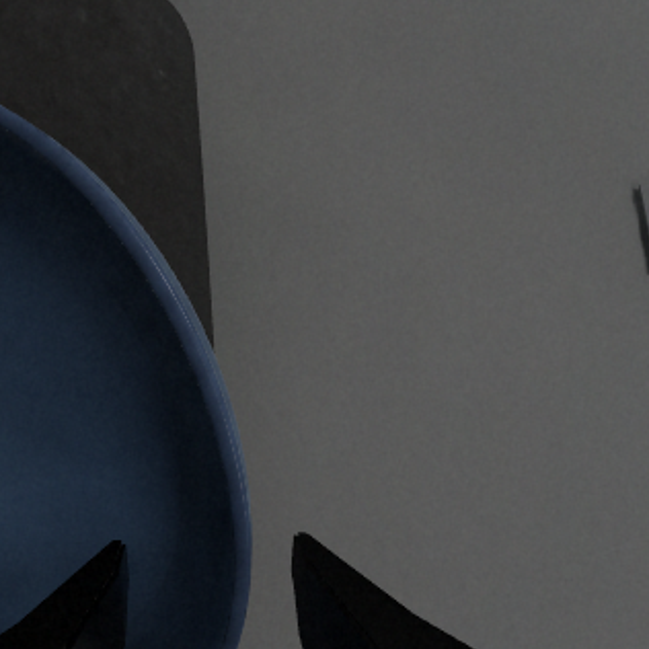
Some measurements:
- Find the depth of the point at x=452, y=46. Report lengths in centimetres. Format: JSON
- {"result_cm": 64.4}
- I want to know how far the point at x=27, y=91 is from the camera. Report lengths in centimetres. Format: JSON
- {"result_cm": 45.6}
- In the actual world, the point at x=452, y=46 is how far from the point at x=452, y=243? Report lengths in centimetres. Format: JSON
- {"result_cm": 22.5}
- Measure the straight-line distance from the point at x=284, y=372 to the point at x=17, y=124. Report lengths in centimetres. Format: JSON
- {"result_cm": 56.2}
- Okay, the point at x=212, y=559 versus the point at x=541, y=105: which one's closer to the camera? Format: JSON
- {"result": "point at x=212, y=559"}
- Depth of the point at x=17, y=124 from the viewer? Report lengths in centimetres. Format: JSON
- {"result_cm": 9.8}
